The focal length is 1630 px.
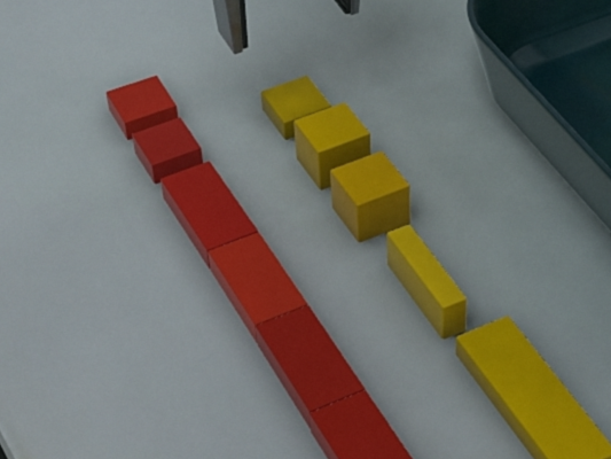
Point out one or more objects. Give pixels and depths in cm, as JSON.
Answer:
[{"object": "dark red block", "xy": [311, 352], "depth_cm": 72.8}, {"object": "long yellow block", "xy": [524, 387], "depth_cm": 70.7}, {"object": "yellow cube", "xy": [373, 184], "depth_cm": 78.6}]

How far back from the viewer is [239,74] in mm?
895

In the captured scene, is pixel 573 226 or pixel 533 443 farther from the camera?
pixel 573 226

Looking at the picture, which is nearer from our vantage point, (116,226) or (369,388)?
(369,388)

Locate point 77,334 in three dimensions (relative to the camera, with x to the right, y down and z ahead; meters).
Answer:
(-0.107, 0.049, 0.762)

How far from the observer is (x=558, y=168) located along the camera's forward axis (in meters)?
0.811

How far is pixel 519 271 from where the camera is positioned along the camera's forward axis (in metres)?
0.775

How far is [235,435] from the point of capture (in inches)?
28.11

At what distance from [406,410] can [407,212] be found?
0.384ft

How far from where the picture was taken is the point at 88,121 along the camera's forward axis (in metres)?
0.873

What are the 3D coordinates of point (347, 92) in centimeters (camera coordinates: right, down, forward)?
(2.3, -7.4, 87.8)

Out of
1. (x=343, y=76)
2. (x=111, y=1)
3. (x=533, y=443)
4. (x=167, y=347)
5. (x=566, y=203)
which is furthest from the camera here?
(x=111, y=1)

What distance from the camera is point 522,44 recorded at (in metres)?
0.885

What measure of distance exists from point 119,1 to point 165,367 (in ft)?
0.939

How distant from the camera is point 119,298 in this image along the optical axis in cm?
77.7

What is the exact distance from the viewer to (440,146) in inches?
33.18

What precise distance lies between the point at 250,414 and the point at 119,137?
0.675 feet

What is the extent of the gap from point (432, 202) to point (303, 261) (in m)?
0.075
